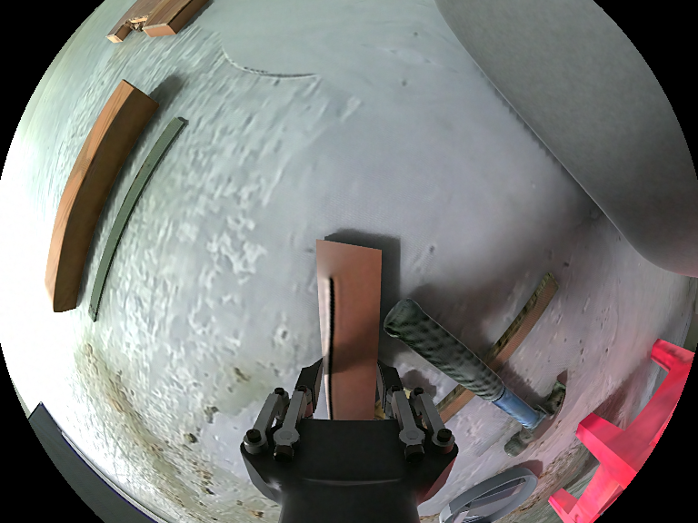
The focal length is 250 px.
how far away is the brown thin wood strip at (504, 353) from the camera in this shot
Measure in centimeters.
Approximately 19.1 cm.
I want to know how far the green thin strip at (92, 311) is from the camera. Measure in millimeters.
Approximately 193 mm.
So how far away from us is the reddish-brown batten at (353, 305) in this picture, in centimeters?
Approximately 17.3 cm.
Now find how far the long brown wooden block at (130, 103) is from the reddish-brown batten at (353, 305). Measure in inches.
Approximately 11.6 in.
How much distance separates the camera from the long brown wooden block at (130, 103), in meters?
Approximately 0.140 m.
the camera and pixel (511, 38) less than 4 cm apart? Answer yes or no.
No.
